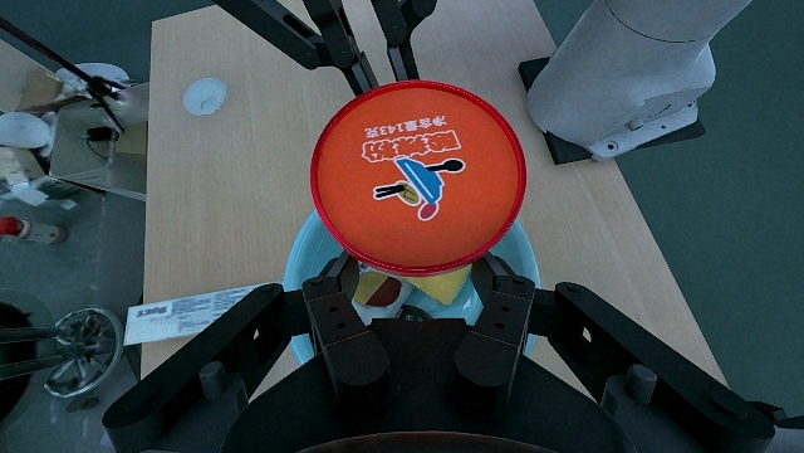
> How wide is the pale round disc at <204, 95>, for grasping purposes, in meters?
Around 0.073 meters
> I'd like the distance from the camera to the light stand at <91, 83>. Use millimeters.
Around 889 millimeters
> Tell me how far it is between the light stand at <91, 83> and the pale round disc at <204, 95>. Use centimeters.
Around 90.3 centimeters
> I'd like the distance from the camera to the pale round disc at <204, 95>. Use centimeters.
Around 42.6 centimeters
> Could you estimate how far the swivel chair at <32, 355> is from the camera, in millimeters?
Around 509 millimeters
